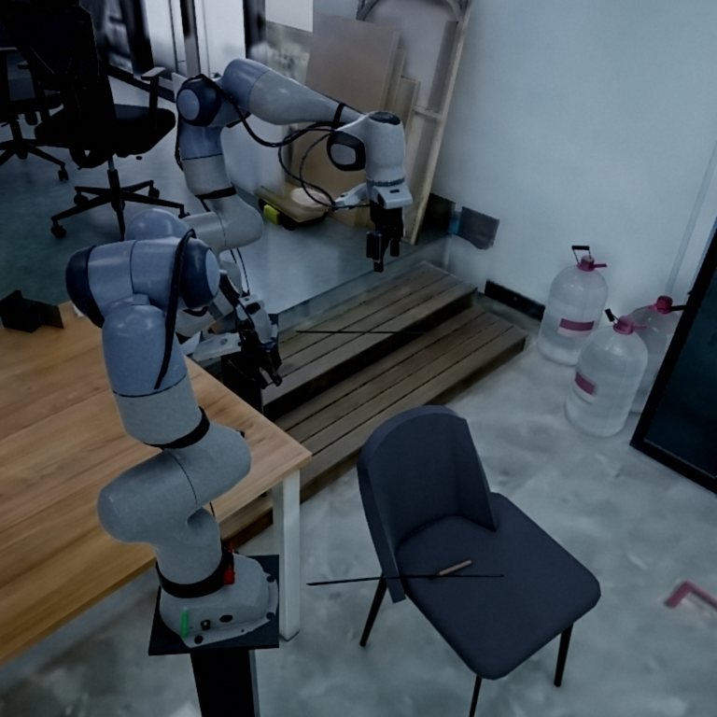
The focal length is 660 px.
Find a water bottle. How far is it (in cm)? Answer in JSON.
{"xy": [604, 368], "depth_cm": 260.6}
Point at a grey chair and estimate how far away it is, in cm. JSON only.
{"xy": [439, 515], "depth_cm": 180.6}
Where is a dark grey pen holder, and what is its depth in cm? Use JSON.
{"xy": [24, 313], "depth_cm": 189.1}
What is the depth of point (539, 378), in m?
3.128
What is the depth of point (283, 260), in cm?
337.1
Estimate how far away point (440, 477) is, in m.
1.736
